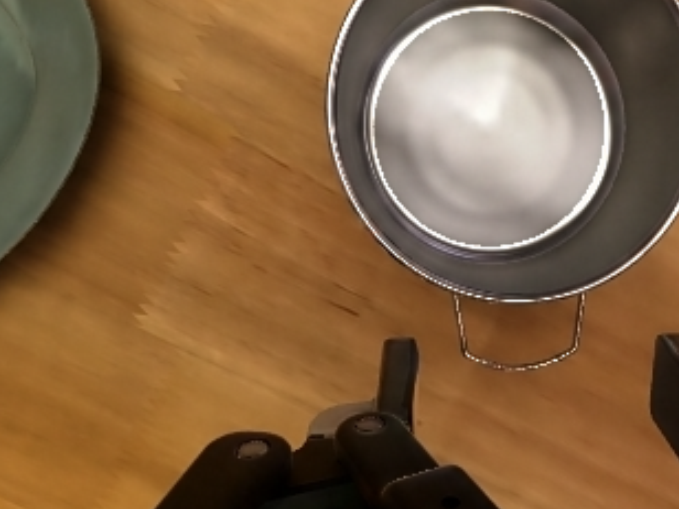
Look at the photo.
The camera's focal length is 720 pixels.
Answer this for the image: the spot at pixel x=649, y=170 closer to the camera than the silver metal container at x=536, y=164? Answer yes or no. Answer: Yes
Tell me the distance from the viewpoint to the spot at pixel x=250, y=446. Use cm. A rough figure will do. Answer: 12 cm
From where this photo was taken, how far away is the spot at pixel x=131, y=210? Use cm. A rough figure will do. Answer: 25 cm
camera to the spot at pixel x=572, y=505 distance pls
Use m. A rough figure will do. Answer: 0.25 m
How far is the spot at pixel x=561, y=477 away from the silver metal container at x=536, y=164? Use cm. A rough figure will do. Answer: 11 cm
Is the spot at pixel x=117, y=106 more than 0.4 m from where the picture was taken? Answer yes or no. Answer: No
